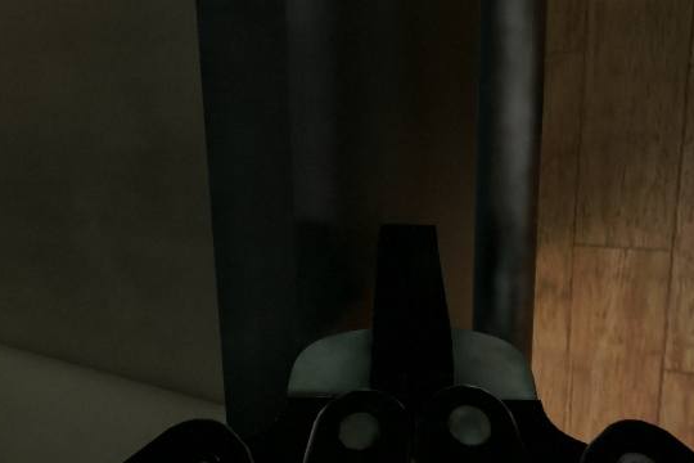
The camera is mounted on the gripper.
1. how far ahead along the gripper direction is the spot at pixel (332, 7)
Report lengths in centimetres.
1.7 cm
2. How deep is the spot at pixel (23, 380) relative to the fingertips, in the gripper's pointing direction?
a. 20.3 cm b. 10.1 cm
b
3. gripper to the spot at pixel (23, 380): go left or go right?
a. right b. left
b
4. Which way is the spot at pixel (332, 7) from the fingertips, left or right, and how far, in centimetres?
left 1.4 cm
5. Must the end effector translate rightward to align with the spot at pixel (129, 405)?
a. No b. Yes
a
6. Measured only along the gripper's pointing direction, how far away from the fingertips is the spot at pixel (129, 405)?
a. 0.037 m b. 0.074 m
b
